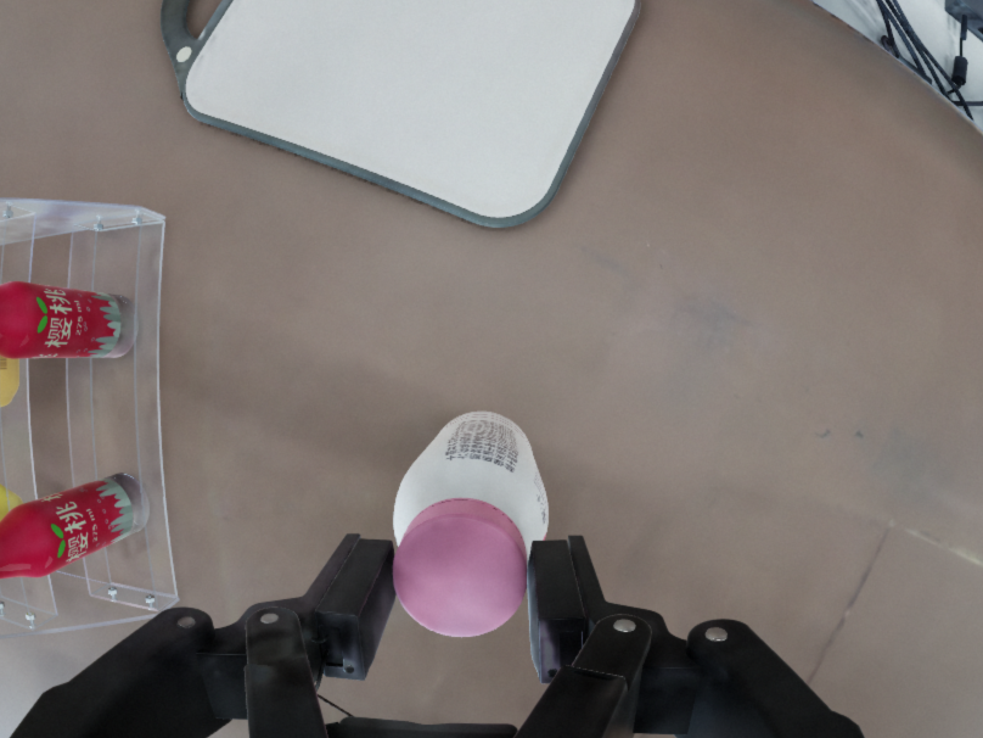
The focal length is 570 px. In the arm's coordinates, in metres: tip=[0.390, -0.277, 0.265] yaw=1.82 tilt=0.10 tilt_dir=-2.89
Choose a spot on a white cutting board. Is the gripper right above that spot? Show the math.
White cutting board: at (471, 72)
Where the gripper would land: (484, 460)
Offset right in the picture ≈ -0.008 m
Offset up in the picture ≈ 0.265 m
Picture right, in the arm's axes = (cos(yaw), sin(yaw)) = (cos(1.82), sin(1.82)) = (-0.247, 0.969)
Picture up, in the arm's axes = (-sin(yaw), cos(yaw)) = (-0.969, -0.247)
Move = offset right · picture right + offset up · picture up = -0.008 · (-0.247, 0.969) + 0.265 · (-0.969, -0.247) = (-0.255, -0.073) m
Target = tip + move = (0.390, -0.277) + (-0.255, -0.073) = (0.135, -0.350) m
Length of the move = √((-0.255)² + (-0.073)²) = 0.265 m
Lined up (within 0.02 m)? 0.265 ≥ 0.02, so no
